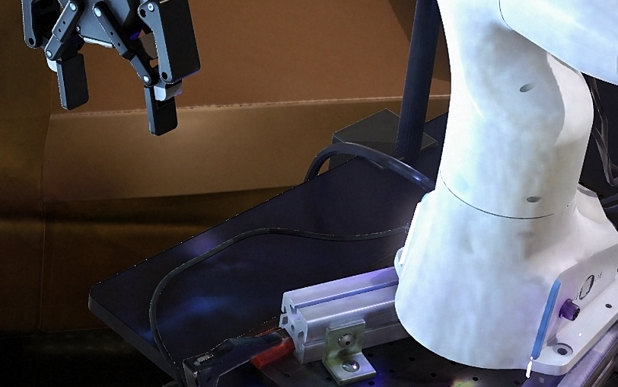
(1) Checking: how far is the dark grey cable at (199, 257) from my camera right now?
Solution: It's about 1.72 metres away.
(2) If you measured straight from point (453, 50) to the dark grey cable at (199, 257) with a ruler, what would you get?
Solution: ~0.37 metres
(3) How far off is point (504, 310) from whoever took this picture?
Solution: Roughly 1.54 metres.
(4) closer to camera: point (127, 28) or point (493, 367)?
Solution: Point (127, 28), by the look of it.
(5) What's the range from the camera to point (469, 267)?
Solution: Its depth is about 1.53 metres.
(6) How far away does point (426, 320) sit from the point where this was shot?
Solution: Point (426, 320) sits about 1.57 metres away.
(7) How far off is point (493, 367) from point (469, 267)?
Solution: Just about 0.09 metres.
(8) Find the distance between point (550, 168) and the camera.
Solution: The camera is 1.47 metres from point (550, 168).
